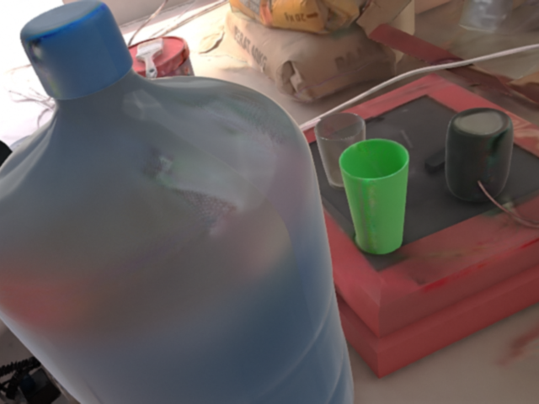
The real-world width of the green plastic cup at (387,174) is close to 64 mm.
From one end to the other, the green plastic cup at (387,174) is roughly 139 mm.
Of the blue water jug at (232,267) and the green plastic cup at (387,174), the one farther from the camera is the green plastic cup.
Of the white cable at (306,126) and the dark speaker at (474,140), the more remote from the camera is the white cable.
